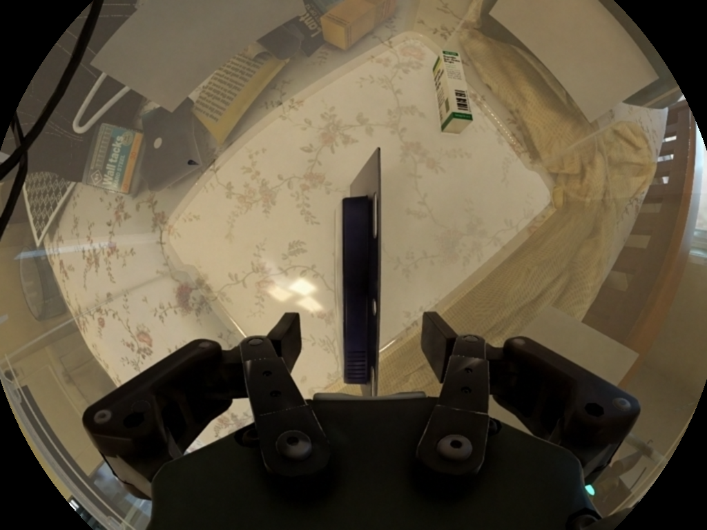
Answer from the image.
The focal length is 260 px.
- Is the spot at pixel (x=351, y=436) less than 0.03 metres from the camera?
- Nope
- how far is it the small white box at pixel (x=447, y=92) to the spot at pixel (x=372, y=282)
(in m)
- ~0.219 metres
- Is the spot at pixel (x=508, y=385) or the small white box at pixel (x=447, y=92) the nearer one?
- The spot at pixel (x=508, y=385) is closest.
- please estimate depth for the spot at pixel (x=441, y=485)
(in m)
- Estimated at 0.028 metres.
